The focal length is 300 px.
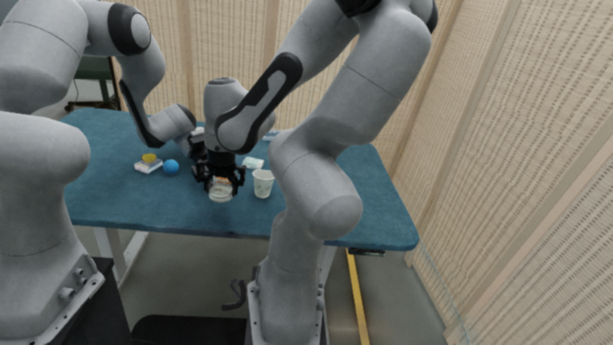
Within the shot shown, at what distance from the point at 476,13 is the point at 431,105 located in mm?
495

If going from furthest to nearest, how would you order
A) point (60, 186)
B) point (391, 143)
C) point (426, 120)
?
point (391, 143), point (426, 120), point (60, 186)

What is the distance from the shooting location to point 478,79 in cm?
134.3

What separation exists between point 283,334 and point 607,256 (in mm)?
968

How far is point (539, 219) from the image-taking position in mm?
1067

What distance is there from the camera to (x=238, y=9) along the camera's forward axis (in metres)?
1.625

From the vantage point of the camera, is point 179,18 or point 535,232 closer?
point 535,232

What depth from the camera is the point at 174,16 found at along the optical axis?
1.688 metres

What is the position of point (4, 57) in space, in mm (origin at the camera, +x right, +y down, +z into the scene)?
(-465, -177, 458)

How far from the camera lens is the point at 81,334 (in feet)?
2.126

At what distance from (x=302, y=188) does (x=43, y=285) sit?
51.8 centimetres

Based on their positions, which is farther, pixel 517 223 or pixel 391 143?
pixel 391 143

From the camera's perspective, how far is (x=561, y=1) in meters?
1.012

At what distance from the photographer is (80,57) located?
1.820 ft

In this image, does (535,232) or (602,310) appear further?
(535,232)

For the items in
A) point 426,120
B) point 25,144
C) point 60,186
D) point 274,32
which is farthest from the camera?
point 426,120

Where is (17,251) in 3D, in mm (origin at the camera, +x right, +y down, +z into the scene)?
(-505, 138, 521)

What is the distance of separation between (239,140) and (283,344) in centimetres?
42.6

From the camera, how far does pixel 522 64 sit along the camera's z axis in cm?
114.6

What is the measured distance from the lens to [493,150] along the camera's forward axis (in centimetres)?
126.6

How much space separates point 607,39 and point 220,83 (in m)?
1.135

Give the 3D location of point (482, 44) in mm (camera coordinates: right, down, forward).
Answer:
(795, -579, 1344)

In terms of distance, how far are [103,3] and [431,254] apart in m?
1.716
